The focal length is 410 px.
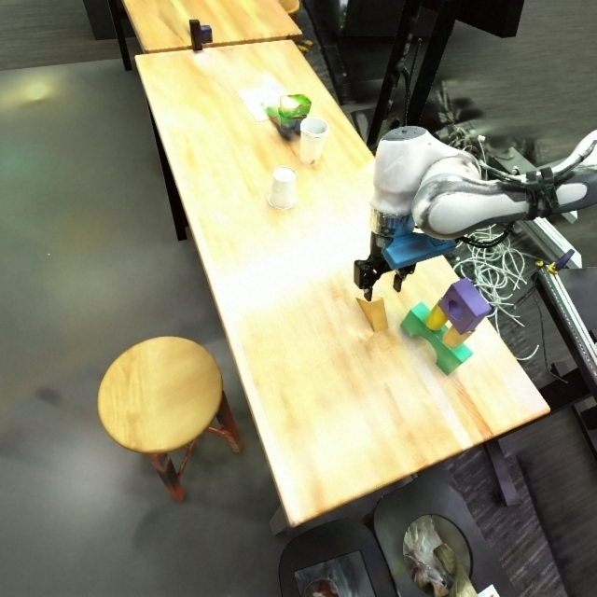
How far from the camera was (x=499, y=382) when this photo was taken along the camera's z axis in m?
0.892

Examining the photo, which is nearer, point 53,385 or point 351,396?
point 351,396

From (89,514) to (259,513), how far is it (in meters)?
0.621

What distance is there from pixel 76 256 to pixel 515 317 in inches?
89.96

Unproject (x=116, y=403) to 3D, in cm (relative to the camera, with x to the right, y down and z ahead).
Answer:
(-48.2, 27.7, 108.0)

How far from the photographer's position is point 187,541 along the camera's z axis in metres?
1.479

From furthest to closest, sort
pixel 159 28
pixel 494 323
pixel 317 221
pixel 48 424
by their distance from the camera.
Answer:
pixel 494 323 → pixel 48 424 → pixel 159 28 → pixel 317 221

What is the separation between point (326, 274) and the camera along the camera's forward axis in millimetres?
999

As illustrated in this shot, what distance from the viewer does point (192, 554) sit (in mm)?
1459

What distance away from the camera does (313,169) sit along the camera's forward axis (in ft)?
3.926

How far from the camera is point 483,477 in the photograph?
1.703m

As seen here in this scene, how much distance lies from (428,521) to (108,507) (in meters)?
1.135

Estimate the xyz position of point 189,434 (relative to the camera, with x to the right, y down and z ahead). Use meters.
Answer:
(-0.281, 0.351, 1.058)

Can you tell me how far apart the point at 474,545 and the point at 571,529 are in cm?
83.2

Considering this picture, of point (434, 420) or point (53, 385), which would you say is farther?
point (53, 385)

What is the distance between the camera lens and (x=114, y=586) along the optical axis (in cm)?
139.0

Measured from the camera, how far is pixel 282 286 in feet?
3.171

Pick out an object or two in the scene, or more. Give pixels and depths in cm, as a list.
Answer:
- white rectangular sheet (262, 101): 134.3 cm
- purple block (457, 307): 77.9 cm
- green arch block (420, 311): 88.0 cm
- triangle block (369, 310): 91.3 cm
- white container (311, 129): 116.7 cm
